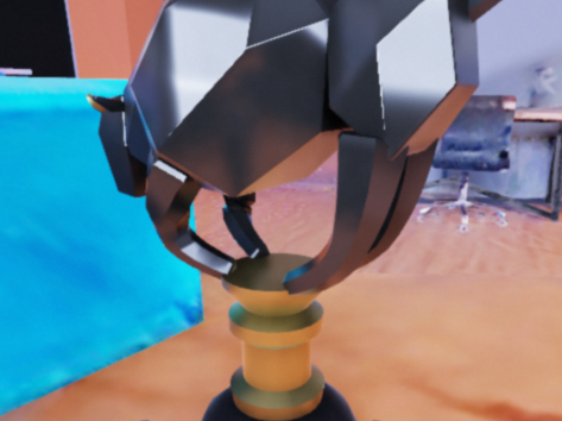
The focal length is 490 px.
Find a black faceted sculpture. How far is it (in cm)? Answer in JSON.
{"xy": [234, 56], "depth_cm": 14.0}
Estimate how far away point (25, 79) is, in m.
0.226
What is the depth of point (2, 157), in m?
0.225
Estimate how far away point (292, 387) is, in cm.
20.2
